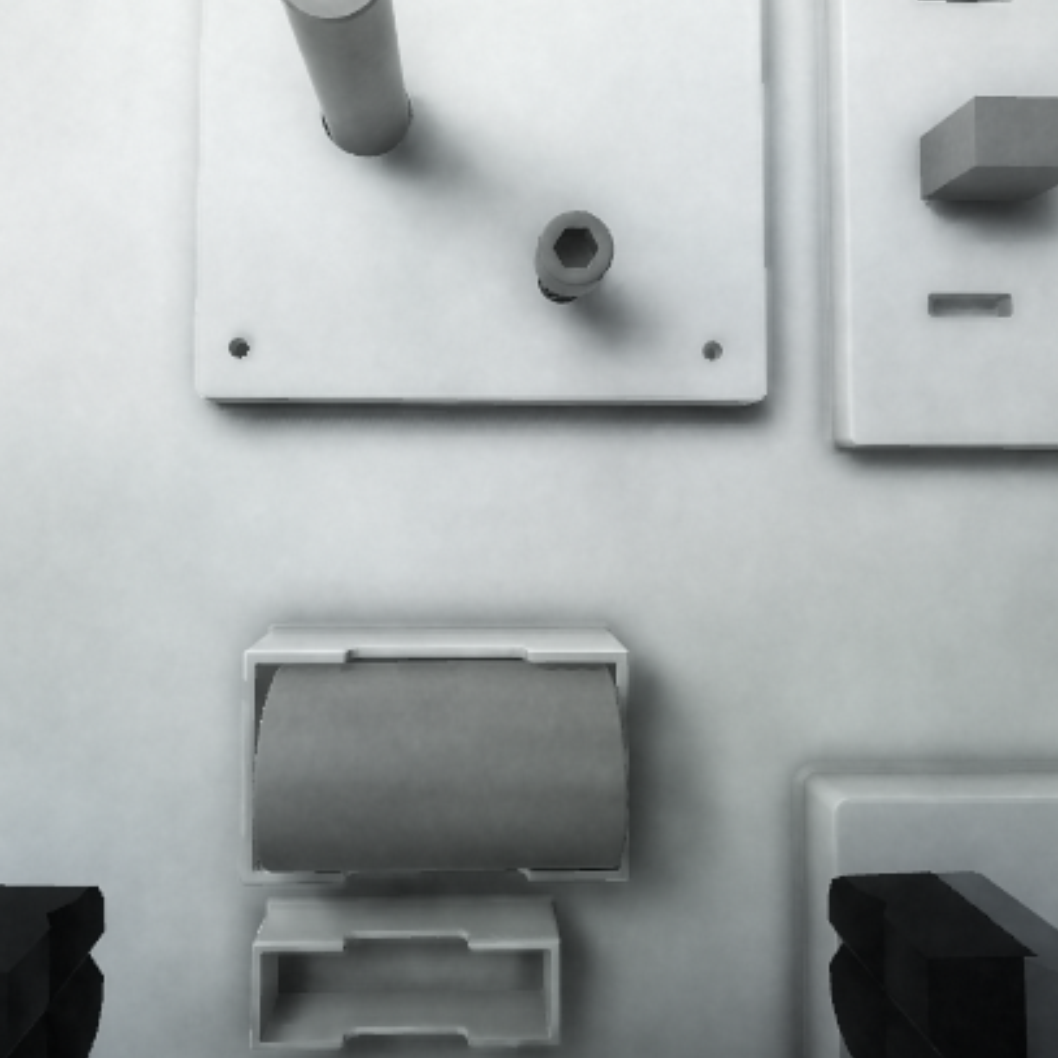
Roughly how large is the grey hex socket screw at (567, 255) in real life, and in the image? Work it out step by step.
True size ≈ 1.4 cm
Edges: (536, 272), (610, 234)
Apparent size = √((610 − 536)² + (272 − 234)²) = 83 px
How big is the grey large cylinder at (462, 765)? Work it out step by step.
True size ≈ 5.7 cm
Edges: (255, 768), (626, 763)
Apparent size = √((626 − 255)² + (768 − 763)²) = 371 px
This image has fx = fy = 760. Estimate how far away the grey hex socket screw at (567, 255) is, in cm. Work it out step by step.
Distance from the camera = focal length × true size / apparent size = 760 × 1.4 / 83 = 12.8 cm
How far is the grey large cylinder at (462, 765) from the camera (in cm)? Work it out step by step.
Distance from the camera = focal length × true size / apparent size = 760 × 5.7 / 371 = 11.7 cm
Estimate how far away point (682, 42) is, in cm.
14.8
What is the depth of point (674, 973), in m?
0.148
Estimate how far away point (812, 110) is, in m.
0.156
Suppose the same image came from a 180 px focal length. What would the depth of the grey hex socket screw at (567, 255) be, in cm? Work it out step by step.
Distance from the camera = focal length × true size / apparent size = 180 × 1.4 / 83 = 3.0 cm
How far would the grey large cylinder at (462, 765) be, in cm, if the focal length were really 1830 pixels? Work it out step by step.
Distance from the camera = focal length × true size / apparent size = 1830 × 5.7 / 371 = 28.1 cm
